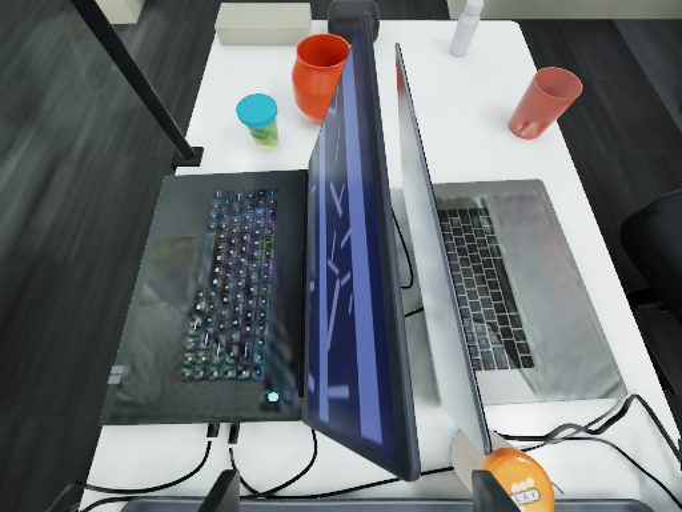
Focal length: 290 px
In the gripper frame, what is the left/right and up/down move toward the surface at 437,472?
Right 11.5 cm, down 16.7 cm.
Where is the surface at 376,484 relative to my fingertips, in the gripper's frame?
Right 3.8 cm, down 17.9 cm, forward 24.3 cm.
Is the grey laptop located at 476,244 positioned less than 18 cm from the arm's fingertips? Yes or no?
No.
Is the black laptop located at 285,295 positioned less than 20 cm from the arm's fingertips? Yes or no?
No.
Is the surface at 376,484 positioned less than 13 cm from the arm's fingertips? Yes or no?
No.
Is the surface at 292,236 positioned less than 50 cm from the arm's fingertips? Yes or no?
Yes.
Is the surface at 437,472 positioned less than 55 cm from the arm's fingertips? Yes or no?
Yes.
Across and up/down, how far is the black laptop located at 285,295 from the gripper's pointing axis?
Left 8.7 cm, up 4.8 cm.
